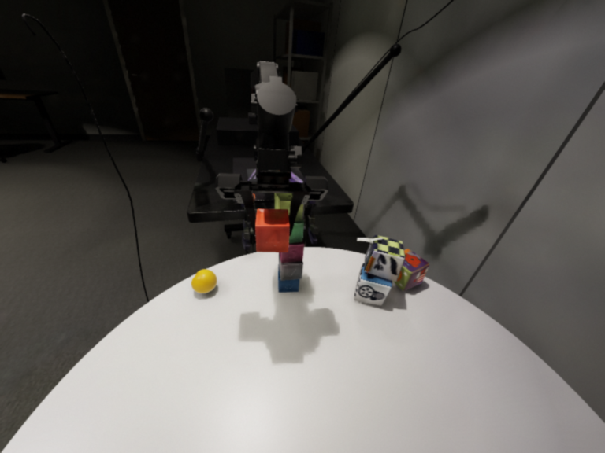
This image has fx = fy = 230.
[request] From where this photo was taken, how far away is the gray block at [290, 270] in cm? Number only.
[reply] 57.2
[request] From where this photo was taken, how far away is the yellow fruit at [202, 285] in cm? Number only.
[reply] 56.3
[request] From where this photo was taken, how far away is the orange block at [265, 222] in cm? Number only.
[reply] 37.2
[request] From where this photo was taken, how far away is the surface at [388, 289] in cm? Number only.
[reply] 56.4
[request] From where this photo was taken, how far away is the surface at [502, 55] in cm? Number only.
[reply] 96.0
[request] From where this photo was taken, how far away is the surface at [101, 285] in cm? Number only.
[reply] 149.6
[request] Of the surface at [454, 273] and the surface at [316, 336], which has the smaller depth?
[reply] surface at [316, 336]
